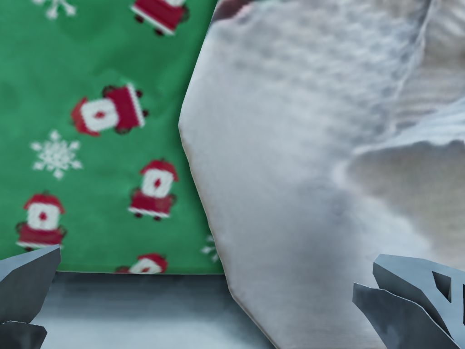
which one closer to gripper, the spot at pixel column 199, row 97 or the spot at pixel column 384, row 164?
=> spot at pixel column 199, row 97
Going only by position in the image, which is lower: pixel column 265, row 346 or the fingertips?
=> Pixel column 265, row 346
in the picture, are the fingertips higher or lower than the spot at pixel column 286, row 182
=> Lower
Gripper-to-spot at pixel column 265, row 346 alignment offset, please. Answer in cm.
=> right 1.8, down 6.8
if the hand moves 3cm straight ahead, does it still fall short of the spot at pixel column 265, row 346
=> Yes
